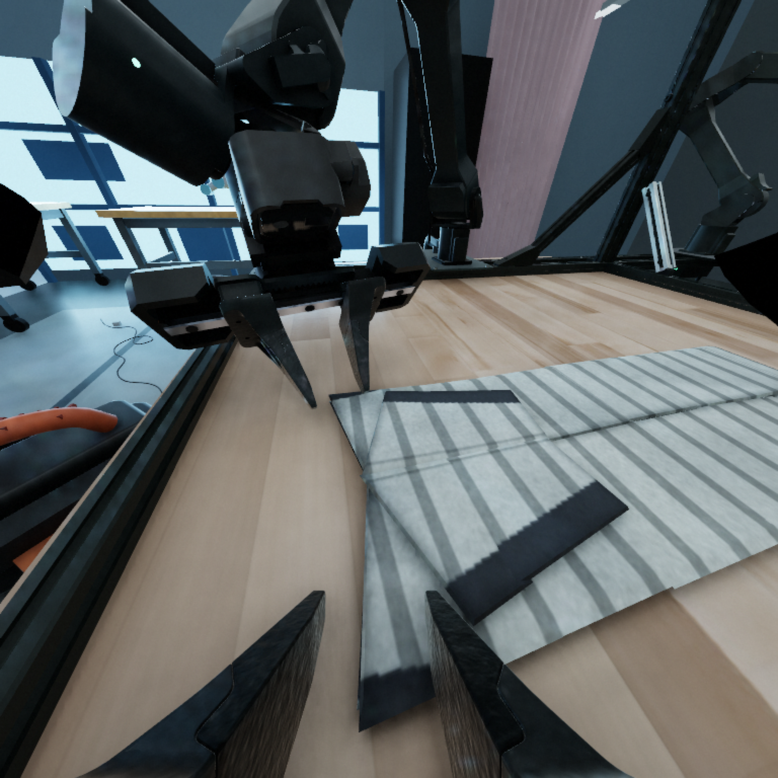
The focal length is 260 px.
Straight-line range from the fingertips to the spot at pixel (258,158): 187mm.
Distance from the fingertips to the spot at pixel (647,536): 129mm.
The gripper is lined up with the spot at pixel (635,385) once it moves 212mm to the right and 86mm up.
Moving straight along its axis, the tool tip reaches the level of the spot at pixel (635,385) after 125mm.
